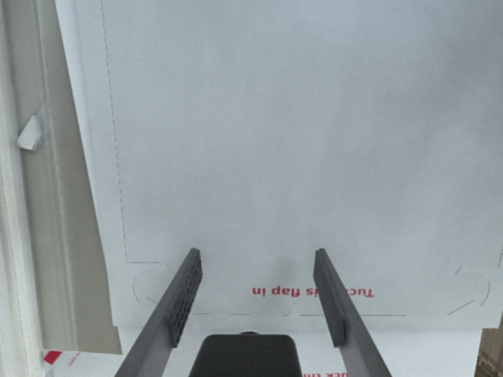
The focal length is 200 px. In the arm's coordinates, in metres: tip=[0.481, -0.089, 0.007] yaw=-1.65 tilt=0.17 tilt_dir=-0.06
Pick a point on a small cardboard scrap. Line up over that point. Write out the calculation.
Small cardboard scrap: pixel (32, 128)
Where the gripper would land: (259, 237)
Gap right in the picture ~ -0.213 m
Gap up in the picture ~ 0.101 m
Picture right, in the arm's axes = (cos(yaw), sin(yaw)) = (cos(-1.65), sin(-1.65)) = (-0.079, -0.997)
Picture up, in the arm's axes = (-sin(yaw), cos(yaw)) = (0.997, -0.079)
Move = gap right * picture right + gap up * picture up = -0.213 * (-0.079, -0.997) + 0.101 * (0.997, -0.079) = (0.118, 0.204) m
New position = tip + move = (0.481, -0.089) + (0.118, 0.204) = (0.599, 0.115) m
Distance to move = sqrt(0.118**2 + 0.204**2) = 0.236 m
Lined up before the move (within 0.02 m)? 0.236 >= 0.02, so no
